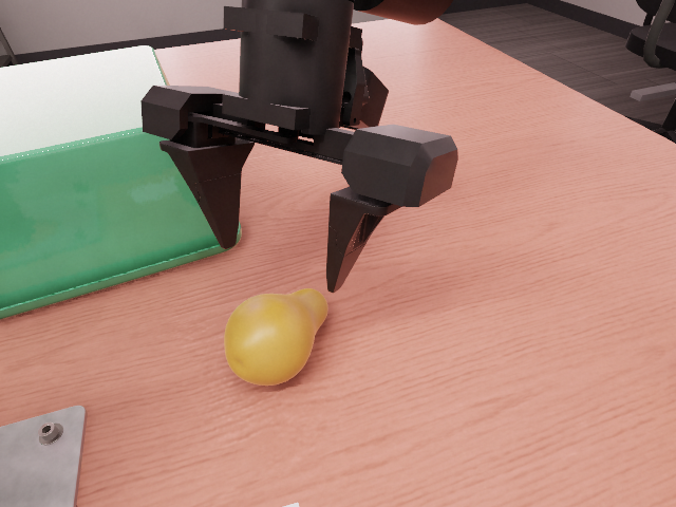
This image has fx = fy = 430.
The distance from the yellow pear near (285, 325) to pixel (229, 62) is 0.716 metres.
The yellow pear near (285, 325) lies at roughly 0.283 metres from the camera.
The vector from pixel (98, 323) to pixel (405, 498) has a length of 0.280 metres.
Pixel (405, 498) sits 0.258 metres from the camera.
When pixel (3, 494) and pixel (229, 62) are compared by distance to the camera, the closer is pixel (3, 494).
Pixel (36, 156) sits 0.329 metres from the camera.
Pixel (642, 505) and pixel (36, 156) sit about 0.470 metres from each other.
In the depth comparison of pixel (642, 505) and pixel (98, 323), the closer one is pixel (642, 505).
